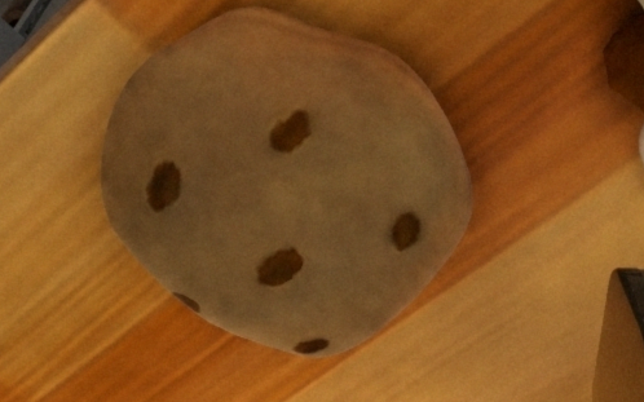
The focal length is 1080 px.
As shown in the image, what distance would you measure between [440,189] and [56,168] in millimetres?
66

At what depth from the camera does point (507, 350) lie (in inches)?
7.67

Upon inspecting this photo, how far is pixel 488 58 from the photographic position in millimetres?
165

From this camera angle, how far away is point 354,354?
0.642ft

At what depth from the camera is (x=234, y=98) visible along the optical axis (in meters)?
0.138

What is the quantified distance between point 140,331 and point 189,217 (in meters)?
0.058

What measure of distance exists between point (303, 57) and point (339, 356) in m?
0.069

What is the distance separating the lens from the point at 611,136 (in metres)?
0.172

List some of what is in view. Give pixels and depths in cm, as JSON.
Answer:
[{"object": "brown spotted food", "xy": [257, 133], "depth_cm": 13.7}]

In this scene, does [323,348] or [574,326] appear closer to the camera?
[323,348]

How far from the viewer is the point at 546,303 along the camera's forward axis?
7.44 inches

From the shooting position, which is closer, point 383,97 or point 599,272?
point 383,97

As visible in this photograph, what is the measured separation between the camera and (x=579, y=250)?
0.601 feet

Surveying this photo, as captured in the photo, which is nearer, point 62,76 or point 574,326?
point 62,76

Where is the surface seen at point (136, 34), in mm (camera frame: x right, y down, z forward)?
(-28, -25, 164)

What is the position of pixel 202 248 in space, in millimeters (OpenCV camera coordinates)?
(-16, 6, 144)

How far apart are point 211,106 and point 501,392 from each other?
91 mm

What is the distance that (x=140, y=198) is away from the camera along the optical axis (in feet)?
0.471
